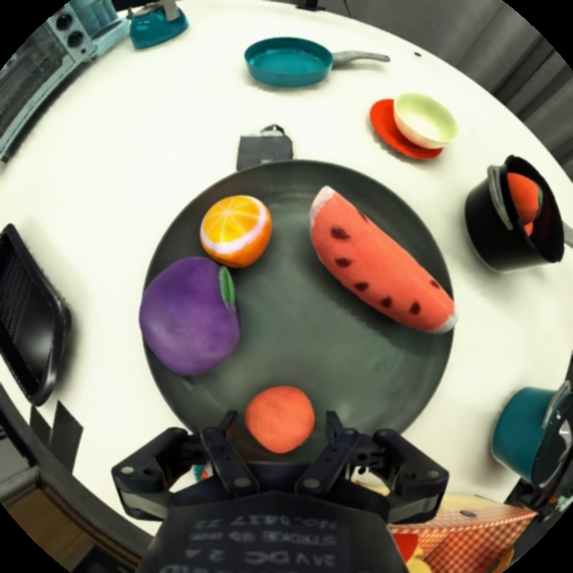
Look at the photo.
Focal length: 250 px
- Need to align with the teal frying pan at pixel 267,54: what's my horizontal and vertical correction? Answer in a sentence.
- The sideways and vertical offset from the gripper's axis to the teal frying pan at pixel 267,54 is 2.4 centimetres to the left and 44.2 centimetres up.
- Which way is the surface at 409,109 from the gripper, left or right? Answer in a sentence.
- The surface at 409,109 lies to the gripper's right.
- To aim at the surface at 375,477, where should the TCP go, across and up or down? Answer in a sentence.
- In the wrist camera view, aligning the jaws with the surface at 375,477 takes a move of 9.3 centimetres to the right and 8.8 centimetres down.
- How far must I translate sideways so my jaws align with the surface at 289,241? Answer in a sentence.
- The arm's lateral step to align the jaws with the surface at 289,241 is 0.6 centimetres to the right.
